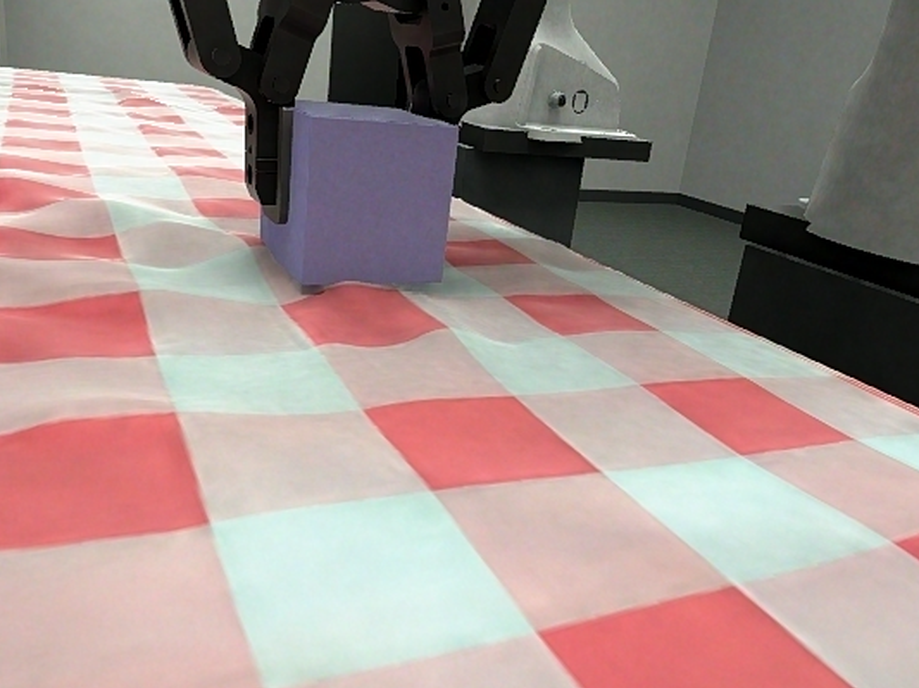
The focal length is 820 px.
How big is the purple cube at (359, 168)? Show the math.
Physical size ~ 6.2 cm
Edges: (347, 281), (367, 105)
Size in pixels = sqrt((367 - 347)**2 + (281 - 105)**2) = 177 px
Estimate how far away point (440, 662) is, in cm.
11.7
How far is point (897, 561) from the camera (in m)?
0.157
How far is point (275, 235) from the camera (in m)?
0.282
